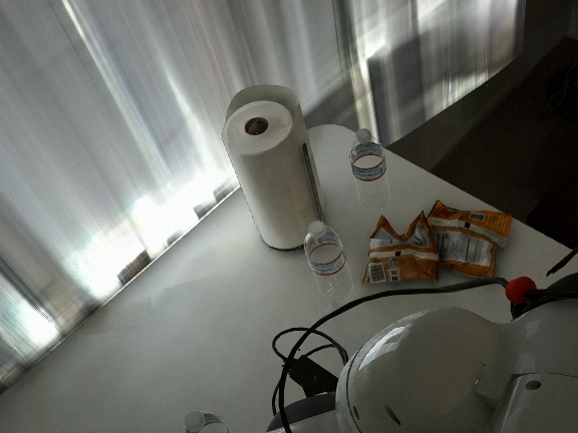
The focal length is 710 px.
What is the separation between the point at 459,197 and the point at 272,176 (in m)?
0.397

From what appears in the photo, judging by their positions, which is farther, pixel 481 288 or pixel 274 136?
pixel 481 288

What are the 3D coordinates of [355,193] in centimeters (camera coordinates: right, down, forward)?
(13.4, -4.5, 143.1)

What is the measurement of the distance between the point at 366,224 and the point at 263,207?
22.7 cm

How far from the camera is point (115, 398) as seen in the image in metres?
1.259

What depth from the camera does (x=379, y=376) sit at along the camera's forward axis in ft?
1.662

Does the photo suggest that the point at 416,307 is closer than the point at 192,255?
Yes

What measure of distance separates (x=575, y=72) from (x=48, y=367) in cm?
202.2

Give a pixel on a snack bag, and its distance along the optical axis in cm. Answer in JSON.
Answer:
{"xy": [471, 237], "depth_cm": 127.6}

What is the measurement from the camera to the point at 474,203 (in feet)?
4.458

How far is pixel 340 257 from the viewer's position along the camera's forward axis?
1.190 meters

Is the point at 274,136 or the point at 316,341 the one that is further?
the point at 316,341

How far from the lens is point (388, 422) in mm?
506

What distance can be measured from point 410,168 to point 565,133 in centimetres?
116.1

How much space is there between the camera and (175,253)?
1432mm

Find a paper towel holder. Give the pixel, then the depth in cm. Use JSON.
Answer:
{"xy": [307, 158], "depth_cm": 124.2}

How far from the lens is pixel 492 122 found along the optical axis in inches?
97.03

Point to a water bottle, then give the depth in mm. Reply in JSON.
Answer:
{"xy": [340, 284], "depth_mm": 1240}

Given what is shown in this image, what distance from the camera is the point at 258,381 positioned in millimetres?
1224

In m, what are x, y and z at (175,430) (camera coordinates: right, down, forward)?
(-0.192, 0.361, 1.199)
